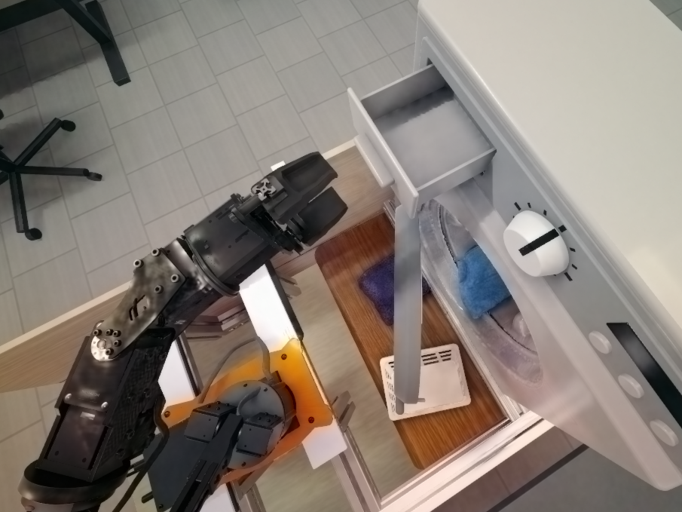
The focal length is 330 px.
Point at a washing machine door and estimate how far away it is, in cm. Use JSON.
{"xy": [411, 356], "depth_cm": 31.4}
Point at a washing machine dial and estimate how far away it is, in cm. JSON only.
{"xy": [548, 252], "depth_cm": 21.5}
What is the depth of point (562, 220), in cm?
20.6
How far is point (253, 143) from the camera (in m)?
1.730
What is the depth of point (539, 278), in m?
0.271
